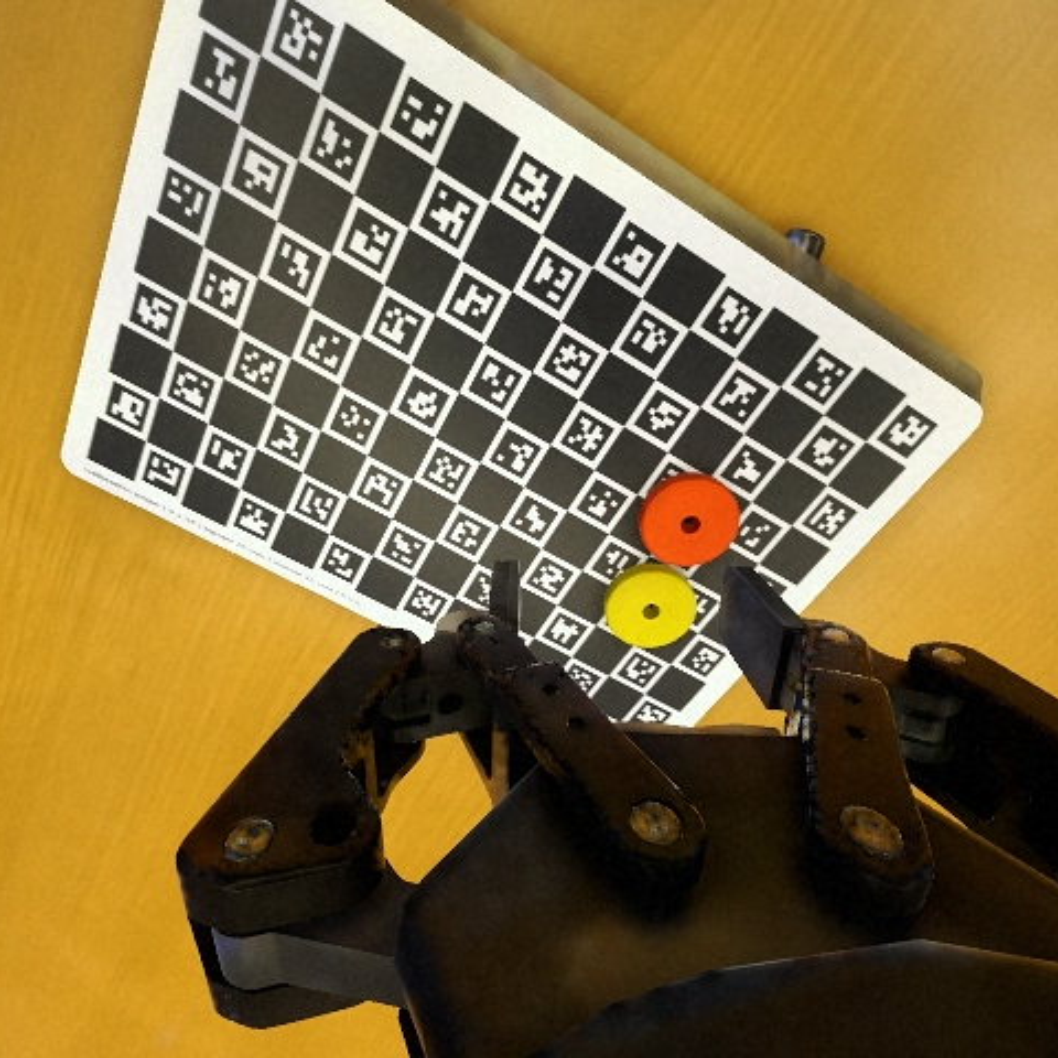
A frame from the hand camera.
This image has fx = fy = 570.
**Question:** Does a 0.02 m opening suffice to grasp the yellow circle at <627, 622> across its width?
[A] No
[B] Yes
**Answer:** [A] No

**Question:** Does a 0.02 m opening suffice to grasp the orange circle at <693, 486> across its width?
[A] Yes
[B] No
**Answer:** [B] No

**Question:** Can you tell how far the yellow circle at <627, 622> is from the camera?
[A] 0.24 m
[B] 0.14 m
**Answer:** [A] 0.24 m

**Question:** Please give distance of the yellow circle at <627, 622> from the orange circle at <693, 486>.
[A] 0.06 m
[B] 0.13 m
**Answer:** [A] 0.06 m

